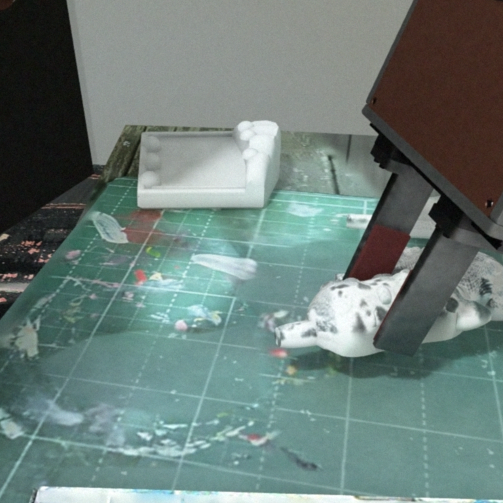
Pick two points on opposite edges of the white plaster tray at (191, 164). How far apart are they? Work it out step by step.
Actual span ≈ 11.4 cm
Opposite edges: (138, 165), (279, 164)
Span in the image = sqrt((279 - 138)^2 + (165 - 164)^2) = 141 px
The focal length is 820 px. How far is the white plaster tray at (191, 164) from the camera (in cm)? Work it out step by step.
Depth = focal length * actual span / span in the image = 820 * 11.4 / 141 = 66.3 cm
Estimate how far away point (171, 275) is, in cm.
54.7
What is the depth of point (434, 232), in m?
0.385
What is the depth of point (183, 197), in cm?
62.8
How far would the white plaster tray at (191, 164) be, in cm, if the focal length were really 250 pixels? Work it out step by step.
Depth = focal length * actual span / span in the image = 250 * 11.4 / 141 = 20.2 cm
